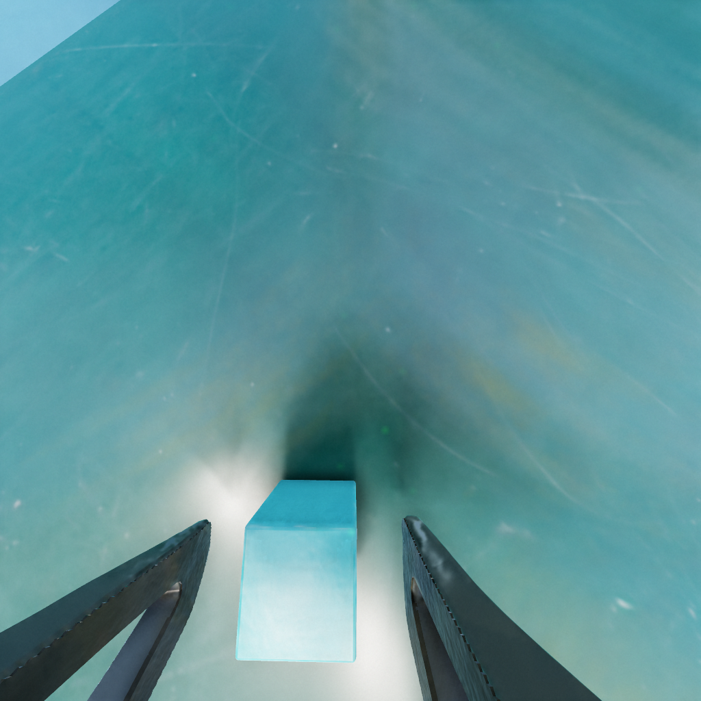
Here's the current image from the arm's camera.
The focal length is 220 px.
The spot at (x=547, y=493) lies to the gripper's right.
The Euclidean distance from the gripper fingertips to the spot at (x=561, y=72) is 24.7 cm.
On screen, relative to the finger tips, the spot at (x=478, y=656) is lower.
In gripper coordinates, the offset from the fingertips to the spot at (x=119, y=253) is 9.5 cm left, 10.2 cm up and 4.2 cm forward.
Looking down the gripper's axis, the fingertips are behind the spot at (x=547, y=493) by 1.4 cm.
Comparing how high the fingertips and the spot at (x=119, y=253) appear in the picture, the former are lower.
